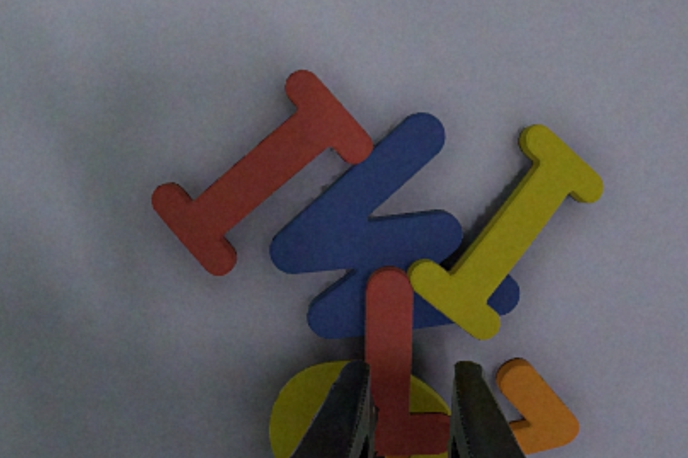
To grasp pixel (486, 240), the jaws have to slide right.
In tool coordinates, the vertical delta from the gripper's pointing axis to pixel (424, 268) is two centimetres up.
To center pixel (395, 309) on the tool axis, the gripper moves zero centimetres to the left and one centimetre up.
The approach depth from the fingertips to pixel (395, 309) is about one centimetre.
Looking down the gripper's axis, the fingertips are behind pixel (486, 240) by two centimetres.
